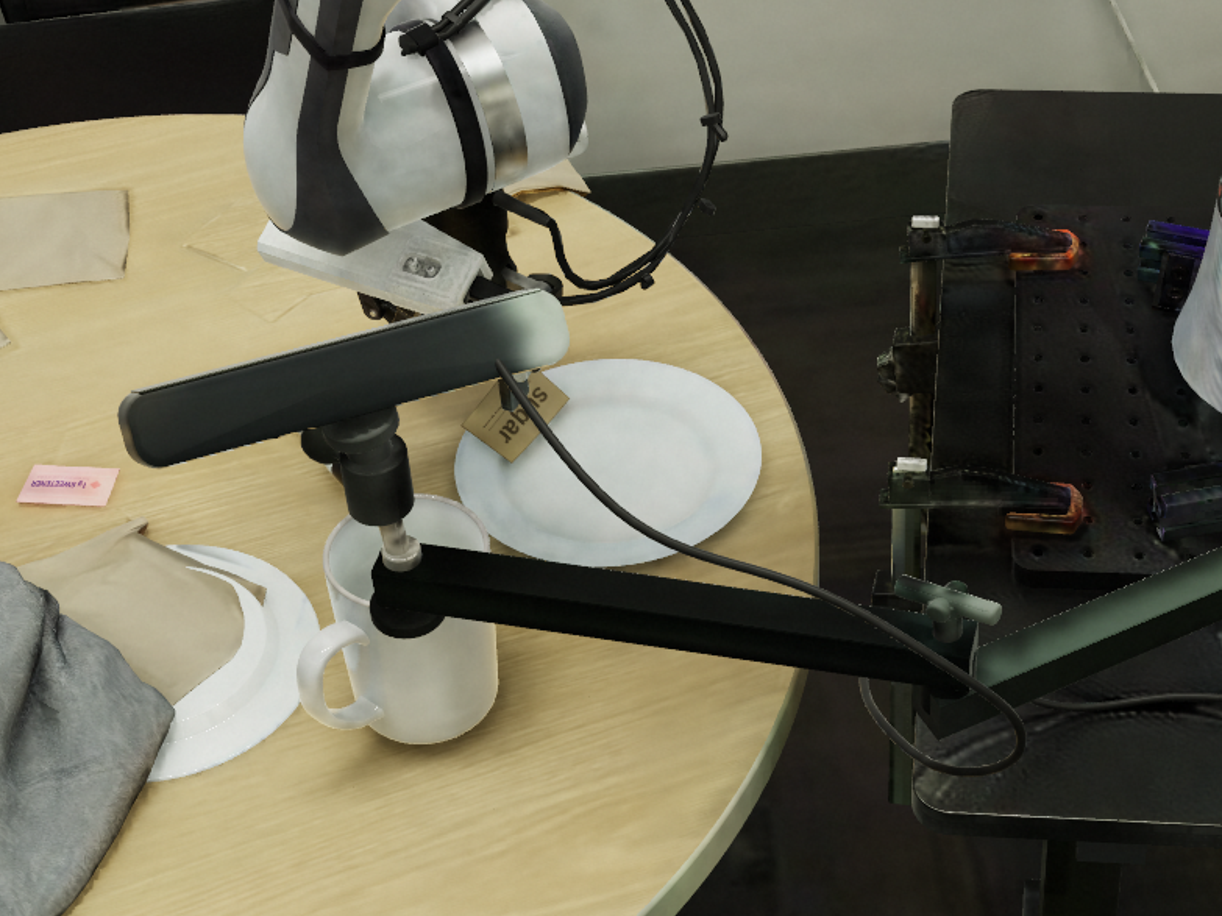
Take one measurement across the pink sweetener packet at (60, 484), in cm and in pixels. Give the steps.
True span ≈ 5.5 cm
Edges: (25, 483), (112, 487)
Apparent span = √((112 − 25)² + (487 − 483)²) = 87 px
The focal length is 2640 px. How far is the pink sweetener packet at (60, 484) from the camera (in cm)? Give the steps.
Depth = focal length × true span ÷ apparent span = 2640 × 5.5 ÷ 87 = 166.9 cm
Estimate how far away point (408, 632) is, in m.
1.09
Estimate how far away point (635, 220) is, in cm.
295.8
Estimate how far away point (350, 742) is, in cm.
148.8
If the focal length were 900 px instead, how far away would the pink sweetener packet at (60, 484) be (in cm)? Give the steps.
Depth = focal length × true span ÷ apparent span = 900 × 5.5 ÷ 87 = 56.9 cm
